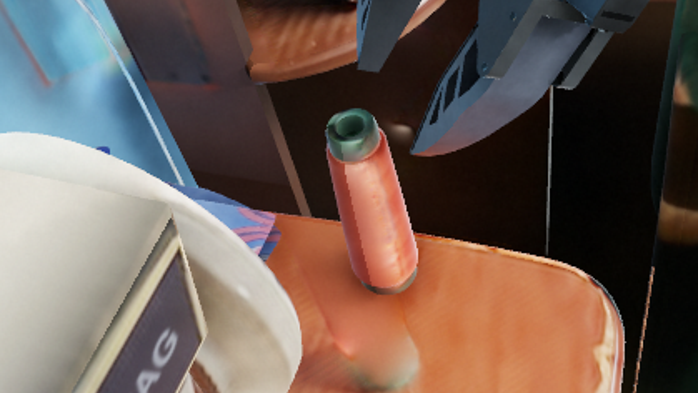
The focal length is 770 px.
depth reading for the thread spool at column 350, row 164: 34 cm.
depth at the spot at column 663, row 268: 69 cm.
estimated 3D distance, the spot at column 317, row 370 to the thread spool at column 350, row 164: 12 cm.
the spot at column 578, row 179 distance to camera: 133 cm.
